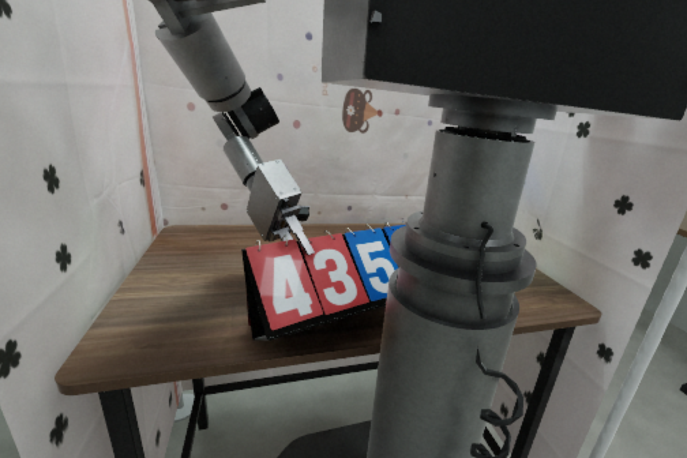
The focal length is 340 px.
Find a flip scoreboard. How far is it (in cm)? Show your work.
Location: (359, 256)
Endpoints: (322, 236), (332, 321)
Size in pixels = sqrt((332 - 322)**2 + (321 - 236)**2) = 86 px
Physical size ~ 15.2 cm
Depth = focal length * physical size / size in pixels = 340 * 15.2 / 86 = 60.1 cm
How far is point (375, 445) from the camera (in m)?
0.473
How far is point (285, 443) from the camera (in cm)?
117.1
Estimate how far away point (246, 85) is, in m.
0.592
